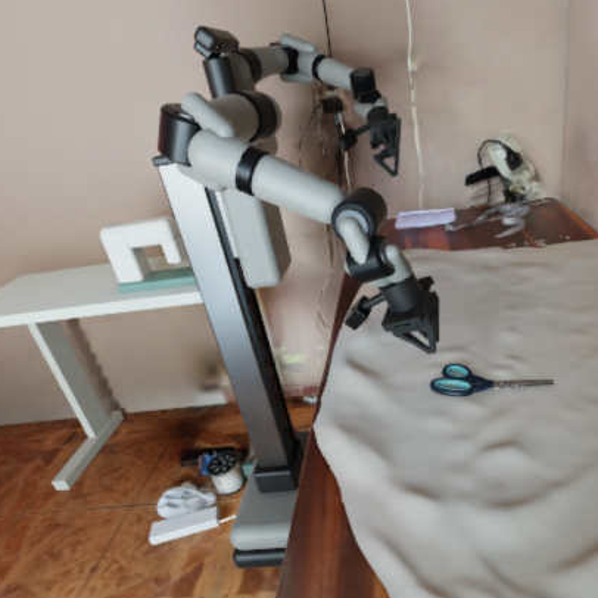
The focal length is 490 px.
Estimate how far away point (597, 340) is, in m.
0.918
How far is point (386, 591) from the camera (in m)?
0.544
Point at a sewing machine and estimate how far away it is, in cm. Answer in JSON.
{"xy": [127, 262], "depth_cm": 163.2}
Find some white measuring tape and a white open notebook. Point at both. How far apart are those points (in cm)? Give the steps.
White measuring tape: pixel (511, 211), depth ≈ 170.8 cm
White open notebook: pixel (404, 223), depth ≈ 170.6 cm
Gap across the image ≈ 38.1 cm
Depth gap = 170.8 - 170.6 = 0.2 cm
Total distance = √(gap across the image² + depth gap²) = √(38.1² + 0.2²) = 38.1 cm
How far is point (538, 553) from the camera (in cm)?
55.5
